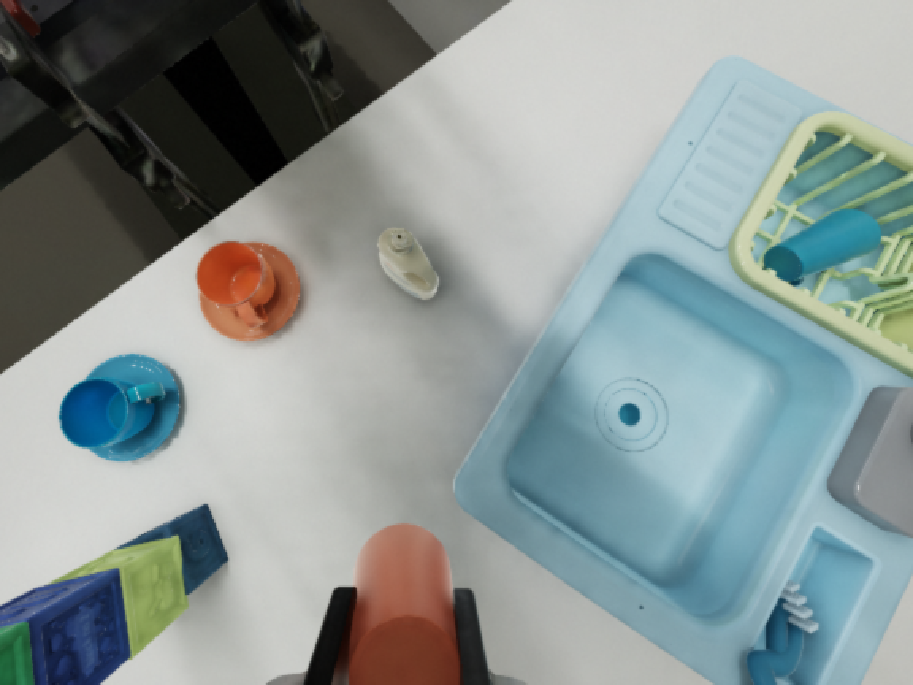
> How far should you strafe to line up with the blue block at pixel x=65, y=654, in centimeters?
left 17.9 cm
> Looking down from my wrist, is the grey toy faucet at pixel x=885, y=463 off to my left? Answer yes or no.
no
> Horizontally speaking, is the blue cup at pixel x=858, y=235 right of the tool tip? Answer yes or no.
yes
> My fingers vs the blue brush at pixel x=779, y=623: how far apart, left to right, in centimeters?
right 22.7 cm
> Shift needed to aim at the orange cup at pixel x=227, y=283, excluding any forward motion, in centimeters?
left 18.0 cm, up 12.0 cm
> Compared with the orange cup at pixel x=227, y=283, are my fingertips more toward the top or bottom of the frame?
bottom
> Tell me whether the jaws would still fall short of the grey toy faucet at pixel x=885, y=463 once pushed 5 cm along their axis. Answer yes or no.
yes
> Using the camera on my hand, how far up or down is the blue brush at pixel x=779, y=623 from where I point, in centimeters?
down 9.6 cm
